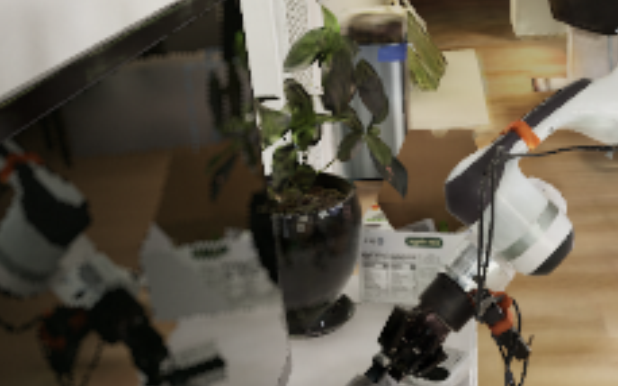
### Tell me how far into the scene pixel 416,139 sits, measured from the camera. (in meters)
1.74 m

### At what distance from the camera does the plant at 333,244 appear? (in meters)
1.54 m

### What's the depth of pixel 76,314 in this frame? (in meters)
0.75 m

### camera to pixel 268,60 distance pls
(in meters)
2.13 m

